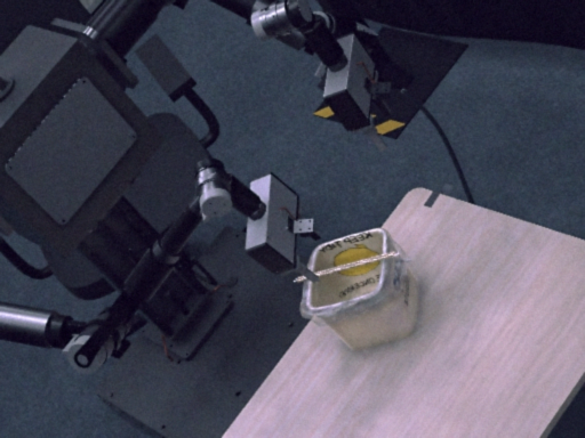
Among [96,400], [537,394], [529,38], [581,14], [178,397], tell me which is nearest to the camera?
[537,394]

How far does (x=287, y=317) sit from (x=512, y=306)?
0.696 metres

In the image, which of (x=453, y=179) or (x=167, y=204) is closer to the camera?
(x=167, y=204)

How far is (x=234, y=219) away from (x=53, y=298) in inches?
24.91

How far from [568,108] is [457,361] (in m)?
1.283

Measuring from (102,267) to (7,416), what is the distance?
1172 millimetres

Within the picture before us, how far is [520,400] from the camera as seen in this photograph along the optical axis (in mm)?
2387

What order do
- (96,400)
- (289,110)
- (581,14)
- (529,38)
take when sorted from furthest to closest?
(289,110), (96,400), (529,38), (581,14)

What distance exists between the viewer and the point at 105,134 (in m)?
2.616

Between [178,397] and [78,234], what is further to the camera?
[178,397]

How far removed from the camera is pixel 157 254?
238.3 cm

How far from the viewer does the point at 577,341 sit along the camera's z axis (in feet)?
7.883

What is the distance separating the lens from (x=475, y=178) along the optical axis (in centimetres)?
362.5

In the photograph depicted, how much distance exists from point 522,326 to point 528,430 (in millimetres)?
215

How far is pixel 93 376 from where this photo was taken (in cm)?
391.9

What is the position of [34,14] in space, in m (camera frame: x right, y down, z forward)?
(-0.625, -0.497, 3.467)

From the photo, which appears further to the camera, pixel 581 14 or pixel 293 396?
pixel 581 14

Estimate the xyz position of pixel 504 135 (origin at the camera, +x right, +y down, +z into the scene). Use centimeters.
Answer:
(54.4, -21.6, 367.1)

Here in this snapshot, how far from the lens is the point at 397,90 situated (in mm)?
3999

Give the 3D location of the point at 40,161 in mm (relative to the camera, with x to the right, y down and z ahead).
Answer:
(-448, -103, 2543)

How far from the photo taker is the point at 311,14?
7.770ft

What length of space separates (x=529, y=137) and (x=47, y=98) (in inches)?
59.15

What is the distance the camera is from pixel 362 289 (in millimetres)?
2707
